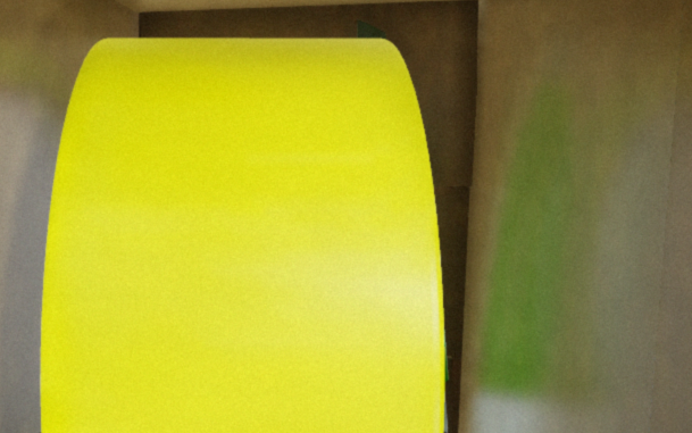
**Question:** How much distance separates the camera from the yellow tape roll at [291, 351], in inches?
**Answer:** 3.4

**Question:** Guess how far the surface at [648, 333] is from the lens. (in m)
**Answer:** 0.095

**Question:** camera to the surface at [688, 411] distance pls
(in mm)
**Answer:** 86

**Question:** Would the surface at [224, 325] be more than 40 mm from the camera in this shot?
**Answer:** Yes

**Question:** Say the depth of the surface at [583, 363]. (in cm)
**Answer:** 11.6

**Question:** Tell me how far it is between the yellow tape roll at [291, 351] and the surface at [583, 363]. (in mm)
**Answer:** 51

